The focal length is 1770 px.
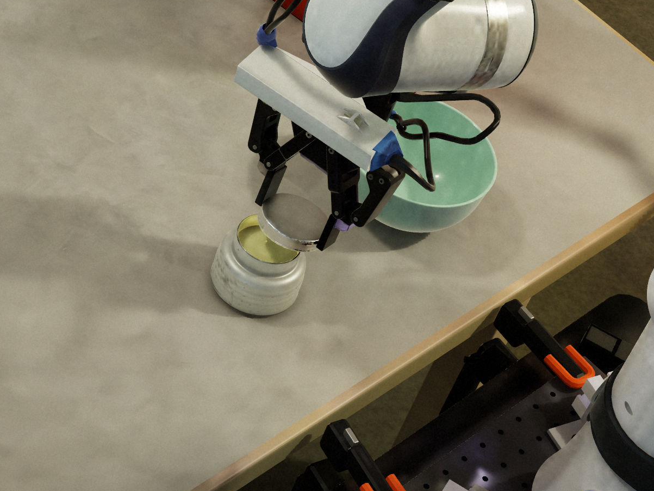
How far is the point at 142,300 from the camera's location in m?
1.537

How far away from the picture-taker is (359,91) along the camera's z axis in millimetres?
1271

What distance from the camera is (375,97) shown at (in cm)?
142.3

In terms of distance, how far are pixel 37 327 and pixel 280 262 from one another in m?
0.218

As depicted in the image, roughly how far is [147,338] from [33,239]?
0.457 ft

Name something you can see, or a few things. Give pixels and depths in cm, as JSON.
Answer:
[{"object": "silver lid", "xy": [297, 226], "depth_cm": 153.4}]

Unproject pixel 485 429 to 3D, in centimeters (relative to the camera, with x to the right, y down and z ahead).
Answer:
(13.8, 15.9, 154.0)

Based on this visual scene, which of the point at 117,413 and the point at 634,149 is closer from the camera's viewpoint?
the point at 117,413

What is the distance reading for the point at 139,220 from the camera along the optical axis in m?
1.600

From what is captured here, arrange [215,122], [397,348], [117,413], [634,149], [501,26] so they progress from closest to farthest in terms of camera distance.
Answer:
[501,26] → [117,413] → [397,348] → [215,122] → [634,149]

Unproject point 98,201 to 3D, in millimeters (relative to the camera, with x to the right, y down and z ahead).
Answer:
(-207, -40, 1602)

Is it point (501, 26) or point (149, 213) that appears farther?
point (149, 213)

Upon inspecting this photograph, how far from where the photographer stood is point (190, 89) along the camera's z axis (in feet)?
5.698

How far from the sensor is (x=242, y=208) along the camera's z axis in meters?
1.645

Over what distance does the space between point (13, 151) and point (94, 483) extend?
0.366 meters

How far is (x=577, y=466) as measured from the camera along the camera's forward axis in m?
1.396

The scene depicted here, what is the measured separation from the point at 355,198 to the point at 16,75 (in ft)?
1.254

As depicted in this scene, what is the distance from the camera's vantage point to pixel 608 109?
189.1cm
